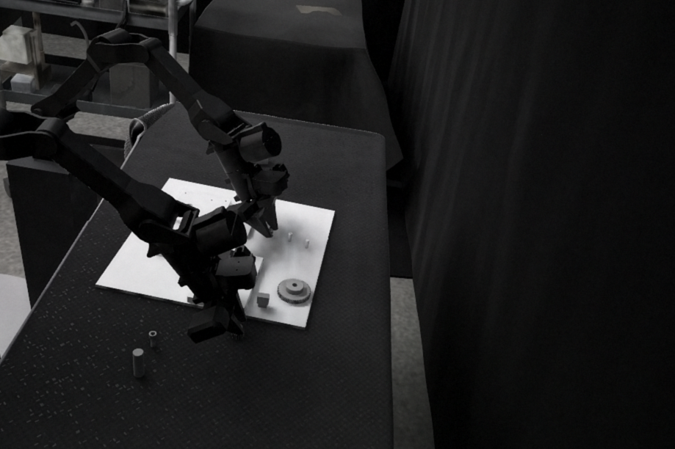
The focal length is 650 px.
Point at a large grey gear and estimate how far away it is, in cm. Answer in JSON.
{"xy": [296, 289], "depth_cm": 119.0}
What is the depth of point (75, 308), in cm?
111.2
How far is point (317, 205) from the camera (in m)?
1.475
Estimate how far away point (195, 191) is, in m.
1.440
